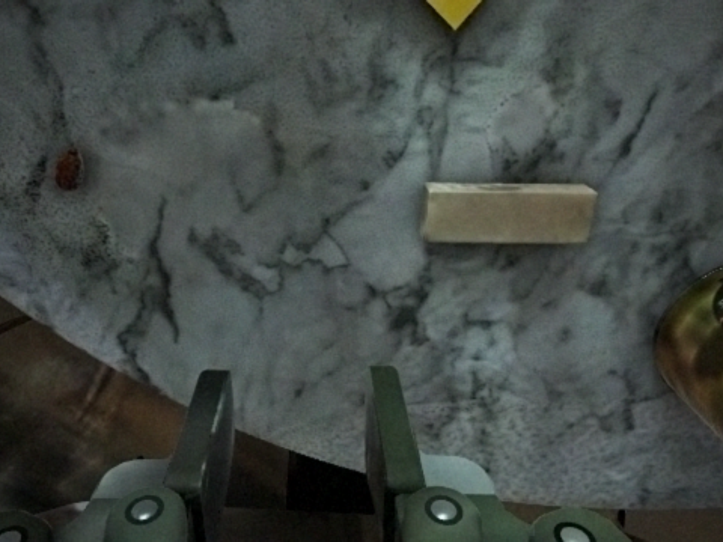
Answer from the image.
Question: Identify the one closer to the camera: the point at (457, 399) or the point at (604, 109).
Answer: point at (604, 109)

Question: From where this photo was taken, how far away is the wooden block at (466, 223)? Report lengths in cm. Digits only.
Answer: 27

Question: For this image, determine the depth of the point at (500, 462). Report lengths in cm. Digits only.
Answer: 34

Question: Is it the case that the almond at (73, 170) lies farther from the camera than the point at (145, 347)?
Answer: no

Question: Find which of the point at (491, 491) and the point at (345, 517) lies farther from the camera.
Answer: point at (345, 517)

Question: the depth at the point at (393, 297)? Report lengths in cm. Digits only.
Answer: 30

